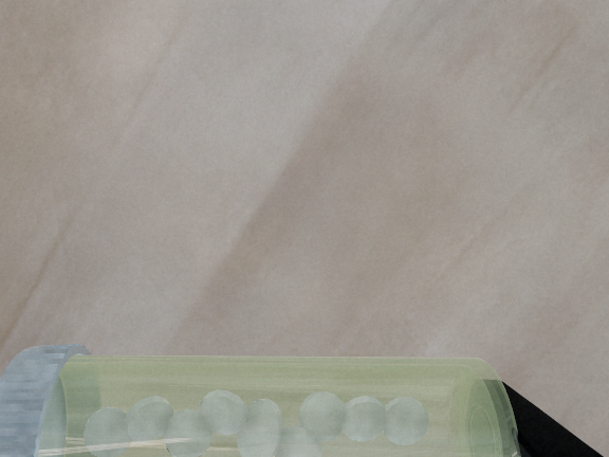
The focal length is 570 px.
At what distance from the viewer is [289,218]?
17.6 centimetres

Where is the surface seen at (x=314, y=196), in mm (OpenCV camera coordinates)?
(3, -10, 175)

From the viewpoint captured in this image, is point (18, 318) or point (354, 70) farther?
point (18, 318)

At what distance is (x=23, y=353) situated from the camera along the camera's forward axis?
73mm

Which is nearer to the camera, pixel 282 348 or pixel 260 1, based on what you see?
pixel 260 1

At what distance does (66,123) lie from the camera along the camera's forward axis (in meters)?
0.175

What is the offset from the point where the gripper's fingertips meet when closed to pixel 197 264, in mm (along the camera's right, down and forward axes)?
(-27, -16, 94)

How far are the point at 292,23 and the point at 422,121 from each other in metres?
0.047

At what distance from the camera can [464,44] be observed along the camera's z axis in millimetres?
163

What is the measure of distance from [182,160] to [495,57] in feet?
0.315

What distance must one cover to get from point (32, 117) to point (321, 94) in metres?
0.090

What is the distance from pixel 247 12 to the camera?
165 millimetres

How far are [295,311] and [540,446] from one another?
11.9 cm

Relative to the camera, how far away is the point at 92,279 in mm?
185

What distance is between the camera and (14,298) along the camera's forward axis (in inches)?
7.40

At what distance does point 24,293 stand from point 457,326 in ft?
0.463

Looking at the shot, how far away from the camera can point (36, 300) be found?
0.616ft

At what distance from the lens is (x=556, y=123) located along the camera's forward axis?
0.544 ft

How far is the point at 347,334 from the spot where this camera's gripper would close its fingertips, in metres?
0.098

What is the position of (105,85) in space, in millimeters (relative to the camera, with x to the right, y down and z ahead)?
(-61, -44, 172)

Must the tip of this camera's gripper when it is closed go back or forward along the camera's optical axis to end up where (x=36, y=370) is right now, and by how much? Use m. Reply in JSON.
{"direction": "back", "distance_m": 0.018}

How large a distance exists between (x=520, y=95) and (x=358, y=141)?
0.047 m

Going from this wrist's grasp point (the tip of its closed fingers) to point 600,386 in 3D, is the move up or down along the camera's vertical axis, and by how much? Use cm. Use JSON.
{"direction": "down", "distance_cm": 2.1}

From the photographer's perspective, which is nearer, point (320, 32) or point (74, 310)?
point (320, 32)

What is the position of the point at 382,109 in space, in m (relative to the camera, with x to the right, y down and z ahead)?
(0.023, -0.035, 0.168)
